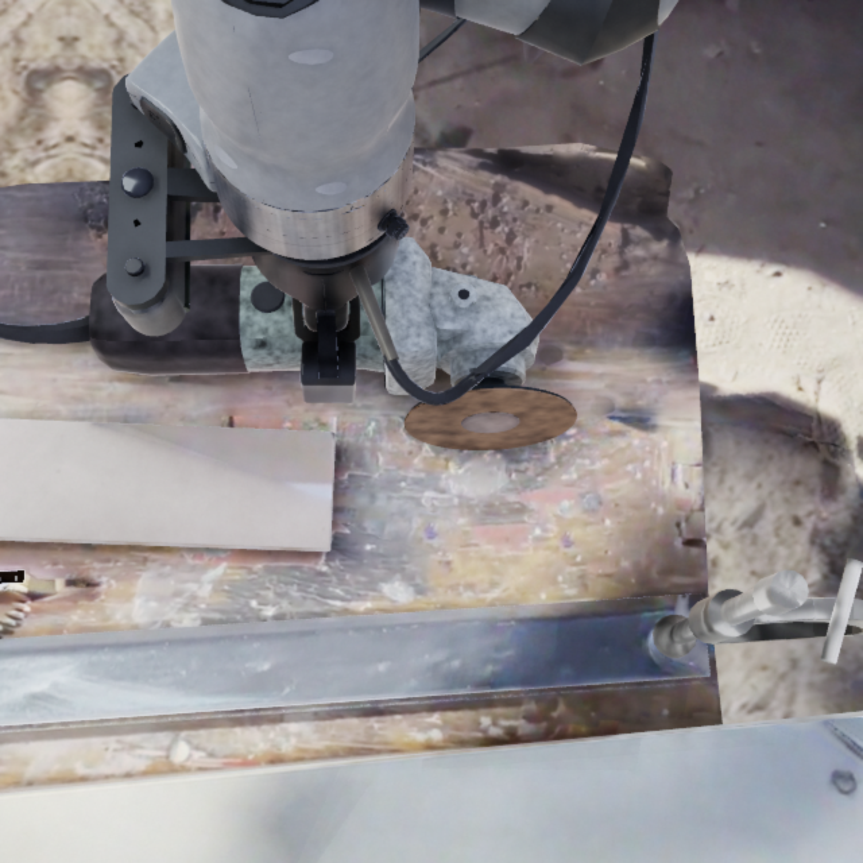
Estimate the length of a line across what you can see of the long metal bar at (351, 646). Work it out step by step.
Physical size ≈ 4.8 cm
Opposite edges: (349, 616), (355, 700)
Apparent size = √((355 - 349)² + (700 - 616)²) = 84 px
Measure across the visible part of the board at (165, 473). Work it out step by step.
Physical size ≈ 7.1 cm
Opposite edges: (163, 546), (168, 424)
Apparent size = √((168 - 163)² + (546 - 424)²) = 122 px
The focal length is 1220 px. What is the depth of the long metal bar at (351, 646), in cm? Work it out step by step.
Depth = focal length · physical size / apparent size = 1220 · 4.8 / 84 = 69.7 cm
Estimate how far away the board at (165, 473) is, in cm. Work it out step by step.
Depth = focal length · physical size / apparent size = 1220 · 7.1 / 122 = 71.0 cm
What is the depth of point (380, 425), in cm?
74.0
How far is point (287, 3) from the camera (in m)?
0.377
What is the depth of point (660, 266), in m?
0.772
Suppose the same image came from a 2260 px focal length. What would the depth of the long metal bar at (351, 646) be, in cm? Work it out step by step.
Depth = focal length · physical size / apparent size = 2260 · 4.8 / 84 = 129.1 cm
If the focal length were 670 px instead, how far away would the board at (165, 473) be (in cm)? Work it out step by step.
Depth = focal length · physical size / apparent size = 670 · 7.1 / 122 = 39.0 cm
